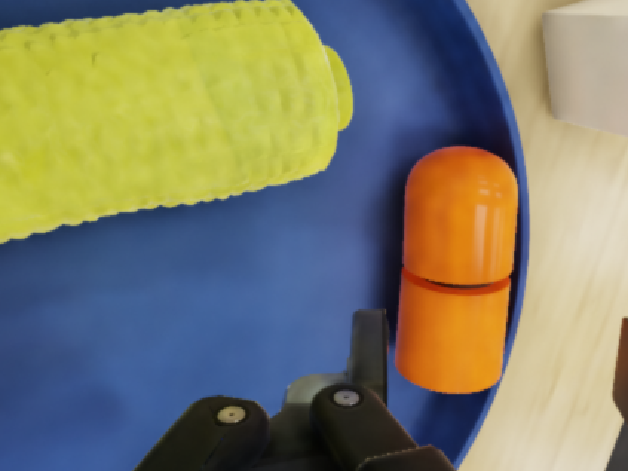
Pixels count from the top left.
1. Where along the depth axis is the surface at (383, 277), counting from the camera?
21.8 cm
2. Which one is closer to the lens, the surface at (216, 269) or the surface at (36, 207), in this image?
the surface at (36, 207)
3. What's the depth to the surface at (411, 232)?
19.6 cm
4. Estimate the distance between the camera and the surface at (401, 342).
20.8 cm
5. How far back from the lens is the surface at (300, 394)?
13.1 cm
